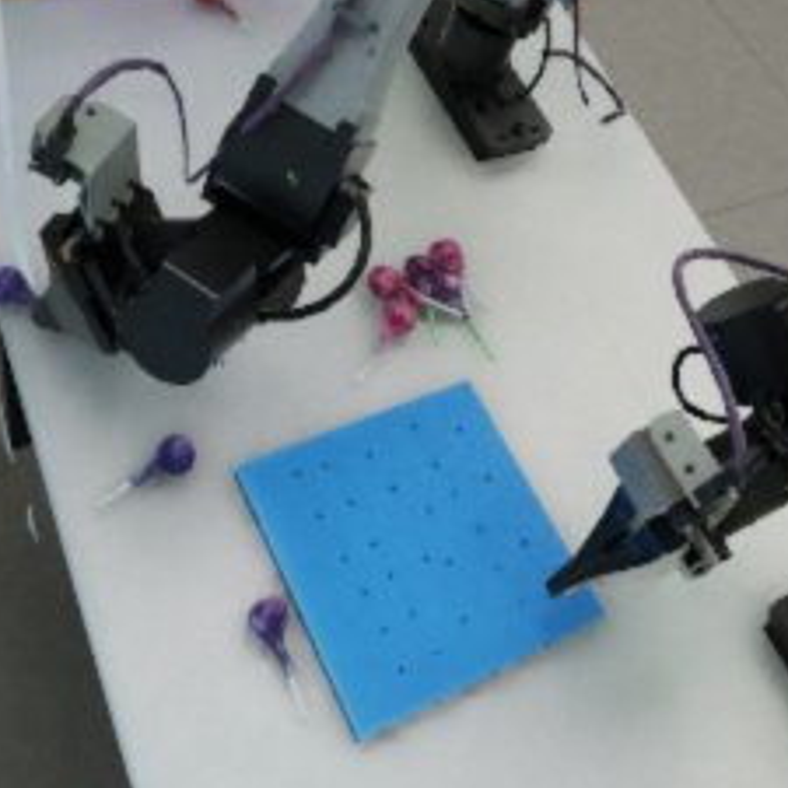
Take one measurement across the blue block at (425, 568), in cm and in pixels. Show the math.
Actual size: about 19.3 cm
Endpoints: (353, 423), (481, 679)
Apparent size = sqrt((481 - 353)^2 + (679 - 423)^2) = 286 px
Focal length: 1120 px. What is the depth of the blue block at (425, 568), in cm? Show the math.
Distance = focal length * actual size / apparent size = 1120 * 19.3 / 286 = 75.6 cm
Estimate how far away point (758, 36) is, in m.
2.390
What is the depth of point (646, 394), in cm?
88.8
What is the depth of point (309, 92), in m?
0.608
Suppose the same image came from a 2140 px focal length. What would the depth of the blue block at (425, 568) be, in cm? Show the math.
Distance = focal length * actual size / apparent size = 2140 * 19.3 / 286 = 144.4 cm
